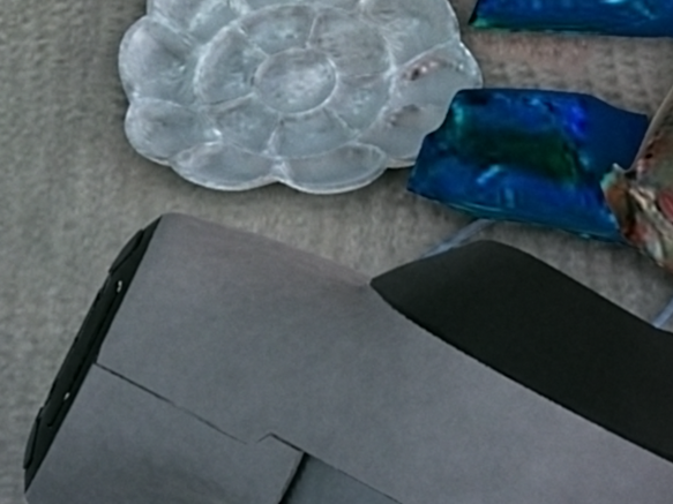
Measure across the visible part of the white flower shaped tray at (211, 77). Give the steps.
Real size ~ 16.7 cm
Edges: (121, 41), (470, 54)
Size in pixels = sqrt((470 - 121)**2 + (54 - 41)**2) = 349 px
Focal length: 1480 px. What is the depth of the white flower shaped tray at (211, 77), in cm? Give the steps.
Distance from the camera = focal length * real size / size in pixels = 1480 * 16.7 / 349 = 70.8 cm
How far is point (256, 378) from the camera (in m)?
0.288
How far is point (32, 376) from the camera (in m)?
0.614
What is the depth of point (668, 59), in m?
0.719
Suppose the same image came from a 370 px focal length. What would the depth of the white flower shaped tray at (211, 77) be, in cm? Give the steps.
Distance from the camera = focal length * real size / size in pixels = 370 * 16.7 / 349 = 17.7 cm
